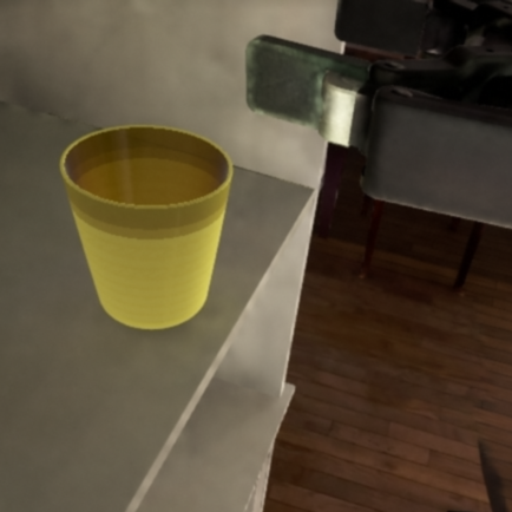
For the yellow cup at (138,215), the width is 6.9cm.
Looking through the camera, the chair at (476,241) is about 205.1cm away.
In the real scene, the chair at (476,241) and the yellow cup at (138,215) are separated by 191.5cm, point to point.
